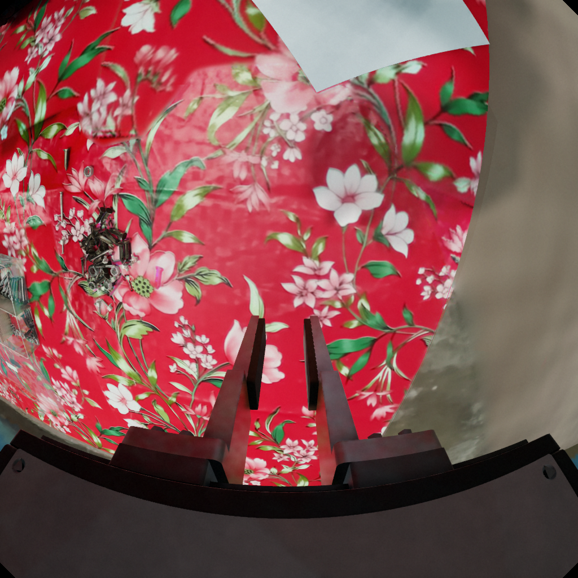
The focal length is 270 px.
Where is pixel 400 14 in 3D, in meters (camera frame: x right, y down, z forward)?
(0.102, -0.252, 0.145)

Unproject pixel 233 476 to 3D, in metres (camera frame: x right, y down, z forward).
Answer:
(-0.015, 0.050, 0.060)

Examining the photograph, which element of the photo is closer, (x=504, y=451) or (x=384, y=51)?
(x=504, y=451)

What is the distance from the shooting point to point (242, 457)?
0.243 feet

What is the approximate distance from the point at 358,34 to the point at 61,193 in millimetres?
331

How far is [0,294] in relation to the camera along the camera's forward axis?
252 millimetres

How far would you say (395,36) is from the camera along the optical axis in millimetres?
157

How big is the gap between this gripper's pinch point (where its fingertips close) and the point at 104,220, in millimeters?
221

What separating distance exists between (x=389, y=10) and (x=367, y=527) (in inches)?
12.79

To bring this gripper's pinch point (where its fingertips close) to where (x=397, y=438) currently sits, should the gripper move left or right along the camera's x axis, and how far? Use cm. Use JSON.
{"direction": "right", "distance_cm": 2.7}

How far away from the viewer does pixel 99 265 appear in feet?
0.793

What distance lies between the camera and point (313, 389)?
90mm

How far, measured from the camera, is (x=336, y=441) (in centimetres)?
6.1

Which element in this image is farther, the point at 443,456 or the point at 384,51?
the point at 384,51

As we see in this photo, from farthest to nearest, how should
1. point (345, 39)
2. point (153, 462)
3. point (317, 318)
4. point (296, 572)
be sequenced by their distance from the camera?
point (345, 39) → point (317, 318) → point (153, 462) → point (296, 572)

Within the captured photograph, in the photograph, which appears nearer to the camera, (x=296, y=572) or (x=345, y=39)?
(x=296, y=572)

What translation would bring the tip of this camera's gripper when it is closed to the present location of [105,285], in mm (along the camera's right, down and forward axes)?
(-195, -25, 115)

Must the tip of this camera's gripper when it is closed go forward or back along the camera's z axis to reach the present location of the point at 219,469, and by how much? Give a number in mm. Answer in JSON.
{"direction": "back", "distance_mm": 84}

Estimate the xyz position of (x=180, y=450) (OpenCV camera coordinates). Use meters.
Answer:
(-0.024, 0.036, 0.051)

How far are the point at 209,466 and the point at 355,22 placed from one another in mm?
301

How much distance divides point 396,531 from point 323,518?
0.013 m

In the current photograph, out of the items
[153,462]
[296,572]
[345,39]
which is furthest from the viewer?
[345,39]

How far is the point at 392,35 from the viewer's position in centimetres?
15.7

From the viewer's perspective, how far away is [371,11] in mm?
147

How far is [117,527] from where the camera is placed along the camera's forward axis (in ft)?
0.093

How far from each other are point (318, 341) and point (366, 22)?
0.873 ft
